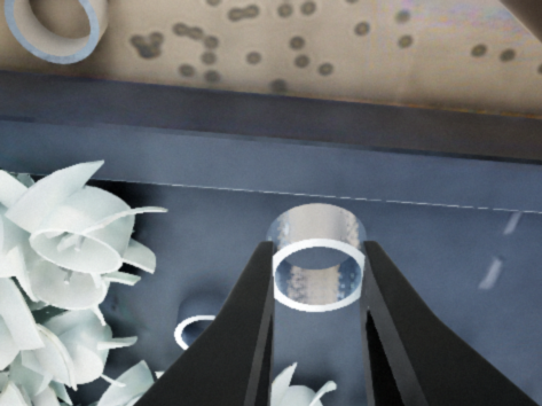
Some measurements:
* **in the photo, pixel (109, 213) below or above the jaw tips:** above
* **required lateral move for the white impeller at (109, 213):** left
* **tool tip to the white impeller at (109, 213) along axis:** 1.1 inches
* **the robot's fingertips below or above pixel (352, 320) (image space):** above
